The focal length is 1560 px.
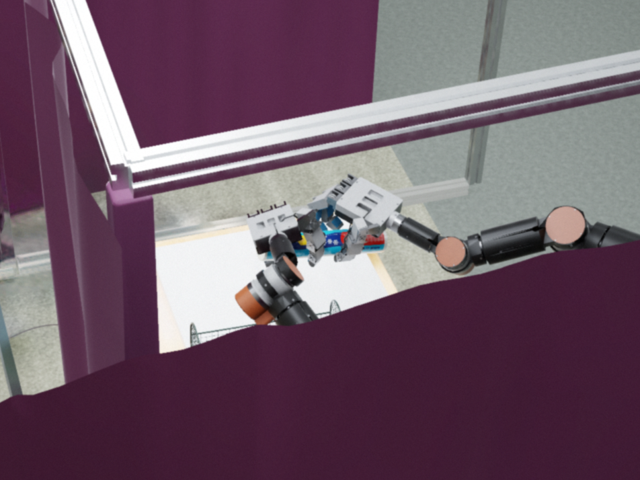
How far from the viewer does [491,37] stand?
446.8 centimetres

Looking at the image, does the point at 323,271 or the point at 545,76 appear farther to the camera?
the point at 323,271

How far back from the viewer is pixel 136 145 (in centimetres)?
183.4

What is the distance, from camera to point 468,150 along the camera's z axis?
4794 mm

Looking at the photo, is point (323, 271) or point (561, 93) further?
point (323, 271)

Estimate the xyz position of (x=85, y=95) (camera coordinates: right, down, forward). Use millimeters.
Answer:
(-290, -179, 1919)

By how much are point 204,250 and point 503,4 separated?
1241 mm

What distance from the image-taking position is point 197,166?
182.6cm

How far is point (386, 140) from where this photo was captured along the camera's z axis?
1909 millimetres

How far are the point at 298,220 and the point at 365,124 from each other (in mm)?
1412

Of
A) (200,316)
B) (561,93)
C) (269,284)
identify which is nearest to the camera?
(561,93)

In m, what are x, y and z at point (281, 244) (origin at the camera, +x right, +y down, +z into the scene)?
(-0.080, 0.009, 3.219)

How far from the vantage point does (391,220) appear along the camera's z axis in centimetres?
335.4

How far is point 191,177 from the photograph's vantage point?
6.018 ft

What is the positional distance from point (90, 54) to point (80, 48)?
15 millimetres

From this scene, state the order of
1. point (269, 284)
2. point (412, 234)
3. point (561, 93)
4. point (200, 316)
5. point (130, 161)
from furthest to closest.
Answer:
point (200, 316) → point (412, 234) → point (269, 284) → point (561, 93) → point (130, 161)

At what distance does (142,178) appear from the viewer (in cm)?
180.8

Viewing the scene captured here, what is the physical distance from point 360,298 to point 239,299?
0.568m

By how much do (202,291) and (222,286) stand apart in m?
0.050

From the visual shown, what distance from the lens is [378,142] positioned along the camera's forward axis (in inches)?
75.03

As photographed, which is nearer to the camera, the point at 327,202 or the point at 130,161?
the point at 130,161

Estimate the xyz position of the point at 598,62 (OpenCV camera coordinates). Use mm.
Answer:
(357, -227, 1996)

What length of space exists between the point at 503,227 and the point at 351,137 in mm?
1495
